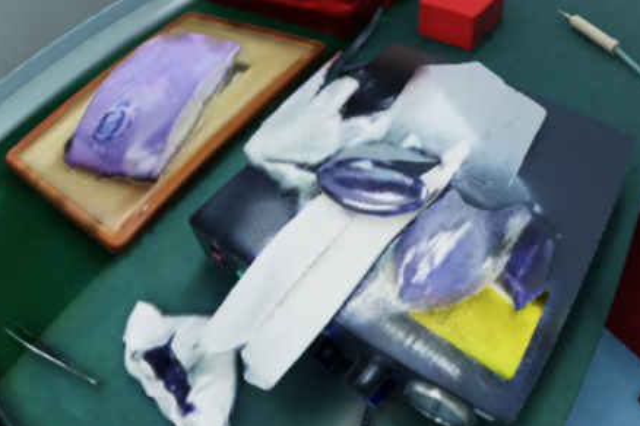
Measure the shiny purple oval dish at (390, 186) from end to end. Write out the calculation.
Actual size: about 7.2 cm
Opposite edges: (315, 178), (427, 196)
Apparent size = sqrt((427 - 315)^2 + (196 - 178)^2) = 113 px
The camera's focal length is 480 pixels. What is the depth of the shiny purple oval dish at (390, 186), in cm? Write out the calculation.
Distance = focal length * actual size / apparent size = 480 * 7.2 / 113 = 30.6 cm
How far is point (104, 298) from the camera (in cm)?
31.6
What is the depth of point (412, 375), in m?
0.239
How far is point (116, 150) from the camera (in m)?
0.380
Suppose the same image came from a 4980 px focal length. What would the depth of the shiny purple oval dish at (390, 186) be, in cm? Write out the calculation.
Distance = focal length * actual size / apparent size = 4980 * 7.2 / 113 = 317.3 cm
